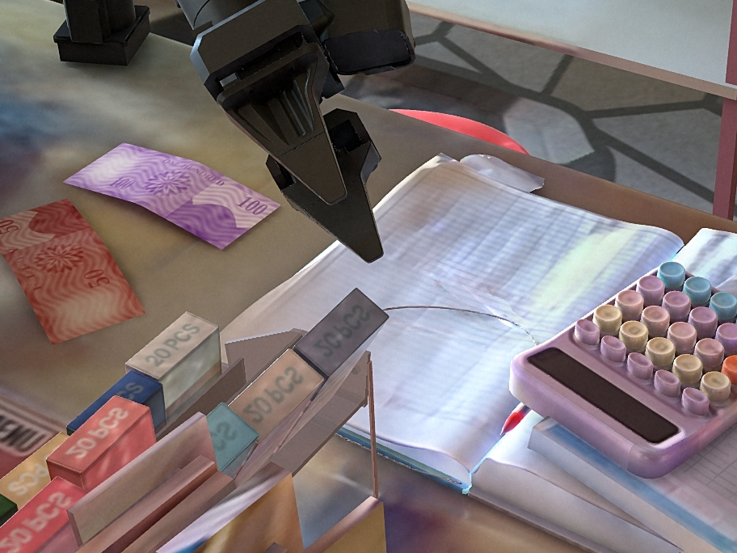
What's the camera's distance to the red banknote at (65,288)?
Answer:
1.104 m
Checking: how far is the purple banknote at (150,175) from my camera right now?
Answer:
1.209 m
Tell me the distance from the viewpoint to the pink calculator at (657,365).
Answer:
0.934 m
